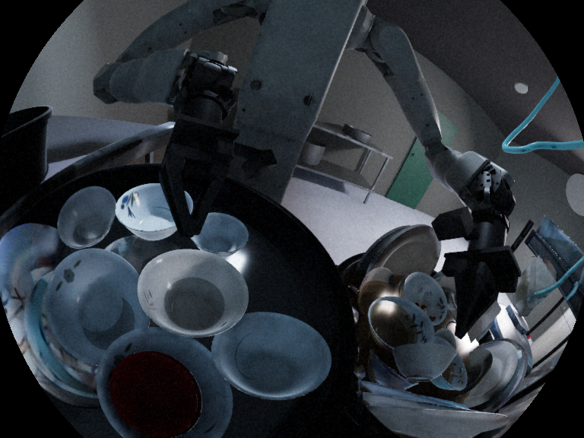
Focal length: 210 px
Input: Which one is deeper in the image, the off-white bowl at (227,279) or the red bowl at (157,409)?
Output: The off-white bowl is further away.
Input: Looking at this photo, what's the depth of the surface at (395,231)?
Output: Depth: 42.1 cm.
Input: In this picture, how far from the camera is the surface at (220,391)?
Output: It's about 15.8 cm away.
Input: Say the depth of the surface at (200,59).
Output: About 20.0 cm.
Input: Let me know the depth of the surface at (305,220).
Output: Approximately 212.1 cm.
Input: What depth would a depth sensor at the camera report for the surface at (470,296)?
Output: I'd estimate 16.1 cm.
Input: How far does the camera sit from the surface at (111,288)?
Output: 20.8 cm.
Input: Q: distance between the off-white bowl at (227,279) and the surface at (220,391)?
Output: 16.6 cm or so.
